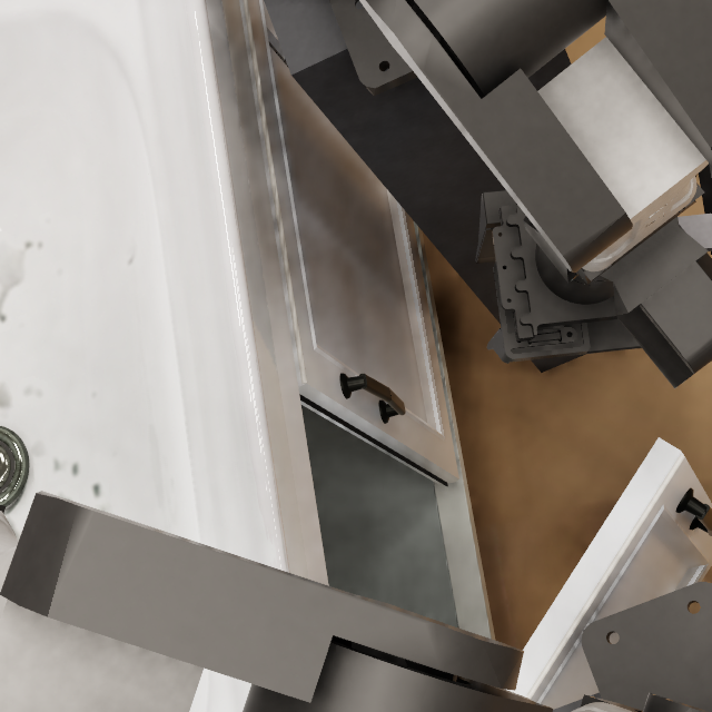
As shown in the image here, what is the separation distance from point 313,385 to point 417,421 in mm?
281

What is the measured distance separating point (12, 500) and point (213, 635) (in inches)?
27.02

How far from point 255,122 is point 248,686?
0.37 m

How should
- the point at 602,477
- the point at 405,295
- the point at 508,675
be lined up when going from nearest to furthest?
the point at 508,675, the point at 405,295, the point at 602,477

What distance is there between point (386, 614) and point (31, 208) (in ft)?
2.40

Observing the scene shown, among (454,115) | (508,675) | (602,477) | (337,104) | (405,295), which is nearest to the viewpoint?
(508,675)

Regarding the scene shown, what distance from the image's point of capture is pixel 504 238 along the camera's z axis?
922 mm

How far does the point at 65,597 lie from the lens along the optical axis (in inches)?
13.87

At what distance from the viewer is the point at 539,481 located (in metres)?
1.54

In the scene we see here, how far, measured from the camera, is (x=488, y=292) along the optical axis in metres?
1.29

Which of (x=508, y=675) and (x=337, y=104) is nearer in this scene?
(x=508, y=675)

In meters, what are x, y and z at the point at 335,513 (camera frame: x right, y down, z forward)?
(-0.018, 0.140, 1.398)

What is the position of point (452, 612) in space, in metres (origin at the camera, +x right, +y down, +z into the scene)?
(0.083, 0.220, 1.349)

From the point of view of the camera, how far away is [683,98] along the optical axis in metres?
0.52

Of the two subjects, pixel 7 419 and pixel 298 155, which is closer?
pixel 7 419

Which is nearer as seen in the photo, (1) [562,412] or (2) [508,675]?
(2) [508,675]

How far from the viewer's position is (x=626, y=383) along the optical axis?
5.055ft

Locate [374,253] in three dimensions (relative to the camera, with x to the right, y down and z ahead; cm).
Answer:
(1.5, -8.4, 127.7)

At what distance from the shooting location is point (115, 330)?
1.00m

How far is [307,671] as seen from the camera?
356 millimetres

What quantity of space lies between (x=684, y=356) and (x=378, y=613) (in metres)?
0.46

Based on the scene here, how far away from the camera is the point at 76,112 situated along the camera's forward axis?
100.2cm

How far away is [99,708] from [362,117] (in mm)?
587
